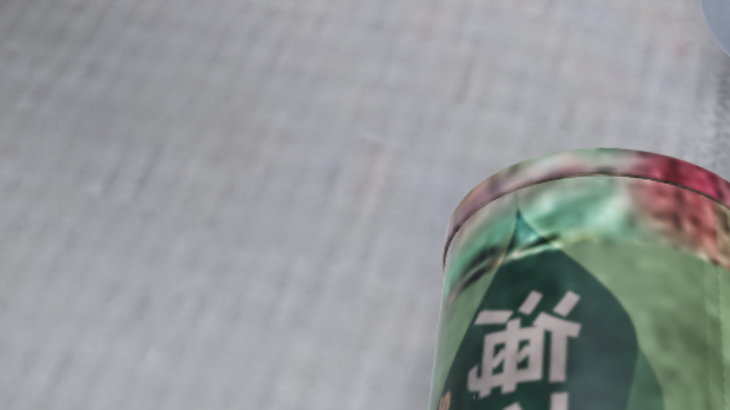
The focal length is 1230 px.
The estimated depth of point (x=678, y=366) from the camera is 20.6 cm.
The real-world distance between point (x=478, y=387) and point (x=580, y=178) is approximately 4.5 cm.
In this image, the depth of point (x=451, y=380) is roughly 22.4 cm.
